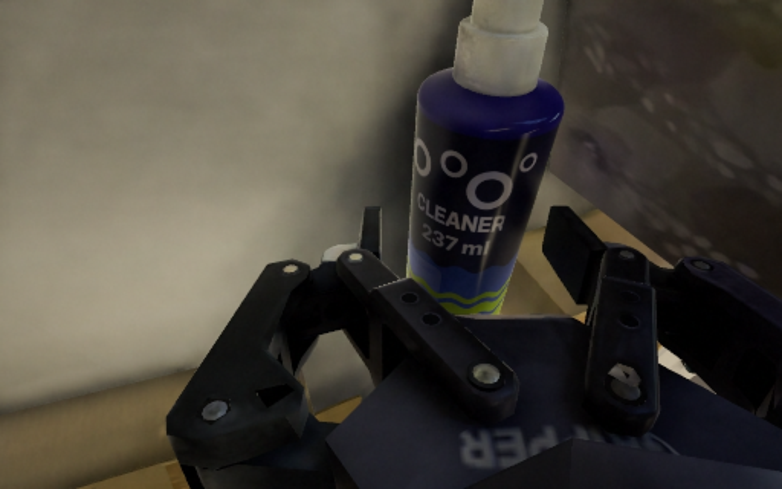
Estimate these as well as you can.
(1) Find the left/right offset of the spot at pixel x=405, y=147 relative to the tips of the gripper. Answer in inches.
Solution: 0.9 to the left
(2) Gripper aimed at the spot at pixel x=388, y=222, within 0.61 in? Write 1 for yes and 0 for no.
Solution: 0
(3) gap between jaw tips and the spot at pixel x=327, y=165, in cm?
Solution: 5.9
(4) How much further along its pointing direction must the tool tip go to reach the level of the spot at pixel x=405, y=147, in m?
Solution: 0.018
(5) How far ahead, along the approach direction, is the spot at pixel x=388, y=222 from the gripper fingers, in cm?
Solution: 2.6
